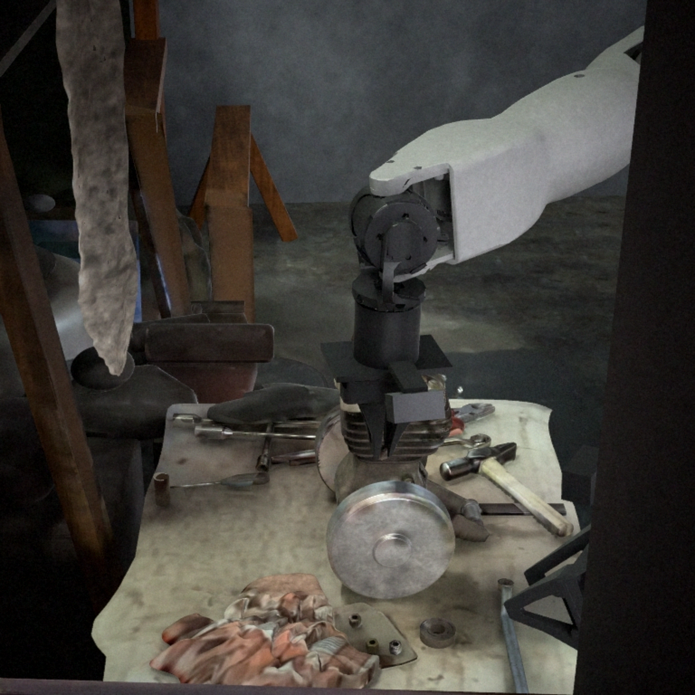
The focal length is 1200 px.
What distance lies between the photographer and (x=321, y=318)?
2.592m

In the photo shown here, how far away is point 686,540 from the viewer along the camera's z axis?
1.522 feet

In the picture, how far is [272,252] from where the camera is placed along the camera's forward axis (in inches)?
115.27

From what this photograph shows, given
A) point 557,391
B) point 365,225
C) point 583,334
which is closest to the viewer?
point 365,225

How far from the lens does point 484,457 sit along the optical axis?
1.430m

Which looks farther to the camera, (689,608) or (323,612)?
(323,612)

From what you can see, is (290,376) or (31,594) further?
(290,376)

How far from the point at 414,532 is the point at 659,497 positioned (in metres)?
0.699

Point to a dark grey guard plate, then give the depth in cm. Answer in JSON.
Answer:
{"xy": [318, 402], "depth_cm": 155.2}

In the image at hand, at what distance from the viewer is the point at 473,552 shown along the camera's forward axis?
1.300 metres

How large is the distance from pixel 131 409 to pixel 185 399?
0.078 metres

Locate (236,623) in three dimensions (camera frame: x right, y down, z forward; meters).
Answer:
(-0.104, 0.260, 1.132)

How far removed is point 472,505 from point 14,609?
592 millimetres

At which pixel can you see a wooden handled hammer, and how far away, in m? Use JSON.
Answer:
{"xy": [494, 455], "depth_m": 1.435}

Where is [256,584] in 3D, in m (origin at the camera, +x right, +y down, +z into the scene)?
(-0.093, 0.242, 1.229)

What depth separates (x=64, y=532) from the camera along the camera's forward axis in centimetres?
145.3

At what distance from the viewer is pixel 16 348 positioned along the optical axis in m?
1.274

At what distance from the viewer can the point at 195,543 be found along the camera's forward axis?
1309mm

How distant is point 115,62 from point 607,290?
1.854 metres
